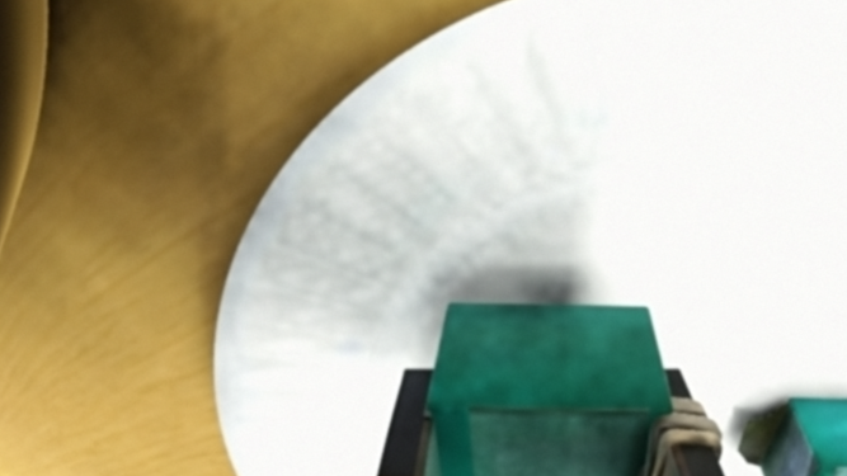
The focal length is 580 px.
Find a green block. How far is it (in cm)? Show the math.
Location: (527, 467)
Endpoints: (434, 422), (652, 422)
Span in pixels = 652 - 434 = 218 px
Real span: about 3.3 cm
Depth = focal length * real span / span in pixels = 580 * 3.3 / 218 = 8.8 cm
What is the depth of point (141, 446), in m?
0.167
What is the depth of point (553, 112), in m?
0.092
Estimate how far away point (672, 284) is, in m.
0.127
